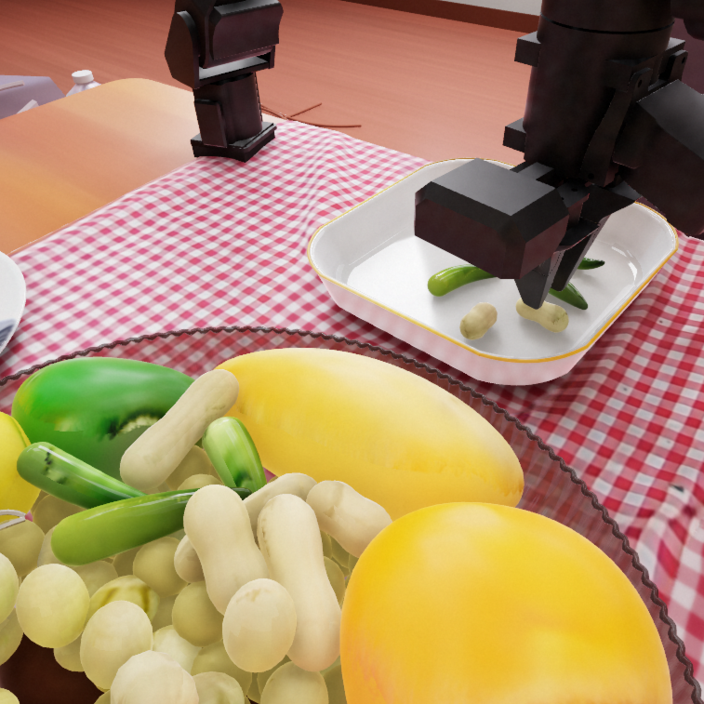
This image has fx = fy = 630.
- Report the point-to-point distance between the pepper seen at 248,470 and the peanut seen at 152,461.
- Roughly 0.029 meters.
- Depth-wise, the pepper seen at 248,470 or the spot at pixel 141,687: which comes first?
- Pretty sure it's the spot at pixel 141,687.
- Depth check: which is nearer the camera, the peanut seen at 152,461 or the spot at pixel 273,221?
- The nearer one is the peanut seen at 152,461.
